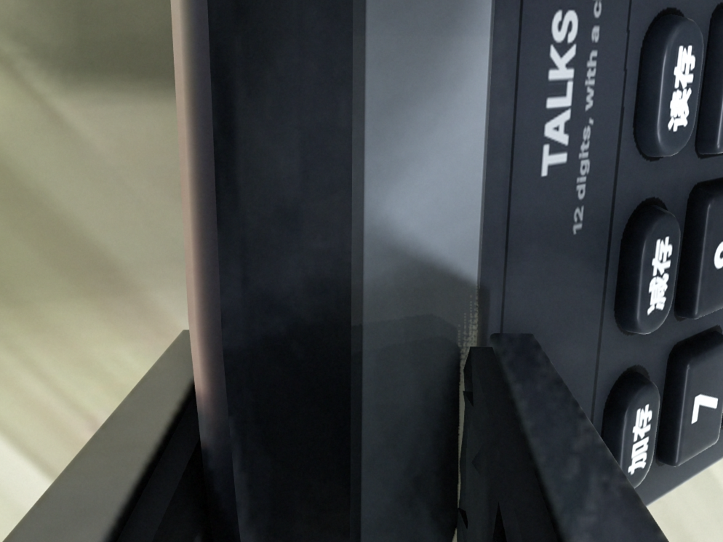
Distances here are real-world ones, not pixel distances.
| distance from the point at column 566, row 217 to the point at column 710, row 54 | 30 mm |
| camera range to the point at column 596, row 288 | 93 mm |
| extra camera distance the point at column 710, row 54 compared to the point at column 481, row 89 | 28 mm |
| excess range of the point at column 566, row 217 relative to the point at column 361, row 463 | 26 mm |
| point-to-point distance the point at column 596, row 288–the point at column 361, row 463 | 44 mm |
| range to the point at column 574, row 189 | 86 mm |
